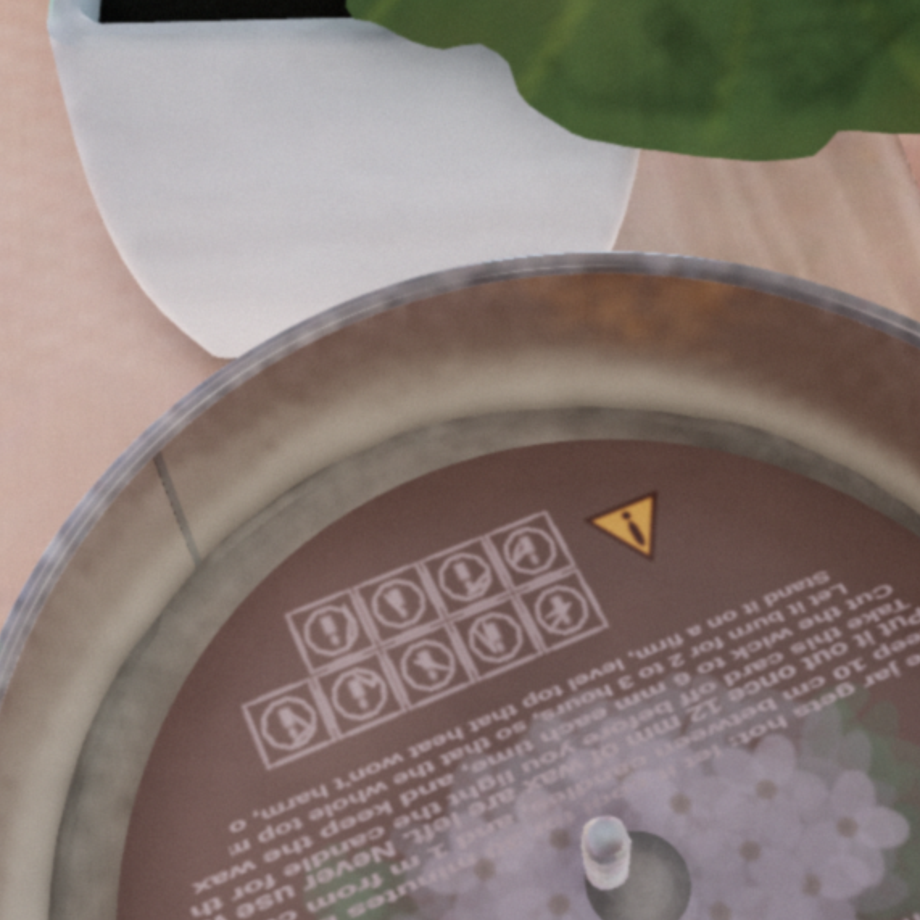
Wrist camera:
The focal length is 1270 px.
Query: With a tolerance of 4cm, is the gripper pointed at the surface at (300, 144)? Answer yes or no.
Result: no
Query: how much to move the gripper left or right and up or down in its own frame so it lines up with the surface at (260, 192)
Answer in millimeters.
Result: It's 34mm left and 49mm up.
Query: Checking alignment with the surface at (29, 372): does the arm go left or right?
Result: Should be left.
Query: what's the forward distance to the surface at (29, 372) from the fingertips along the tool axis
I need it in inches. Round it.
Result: Something like 3in.
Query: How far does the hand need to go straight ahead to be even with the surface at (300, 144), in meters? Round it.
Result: That'd be 0.05m.
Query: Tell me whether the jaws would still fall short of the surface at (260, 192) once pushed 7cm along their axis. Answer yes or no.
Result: no
